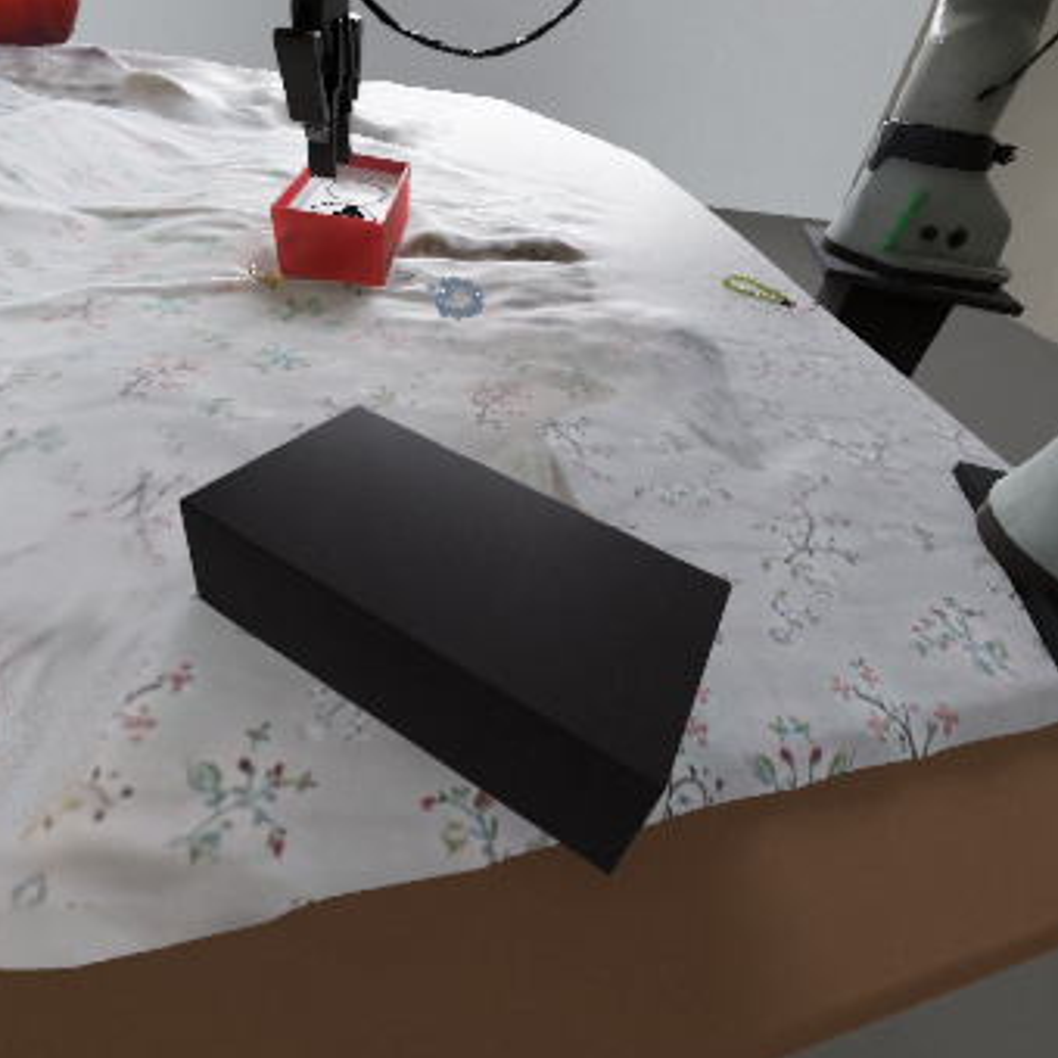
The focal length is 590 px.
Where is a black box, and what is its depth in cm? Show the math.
Position in the image: (393, 549)
Edge pixels: (262, 457), (681, 737)
Span in pixels = sqrt((681 - 262)^2 + (737 - 457)^2) = 504 px
Real span ≈ 18.2 cm
Depth = focal length * real span / span in pixels = 590 * 18.2 / 504 = 21.3 cm
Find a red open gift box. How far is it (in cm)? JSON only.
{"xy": [340, 247], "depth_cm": 50.6}
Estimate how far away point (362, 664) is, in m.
0.199
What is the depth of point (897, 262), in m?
0.717
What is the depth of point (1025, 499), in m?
0.323
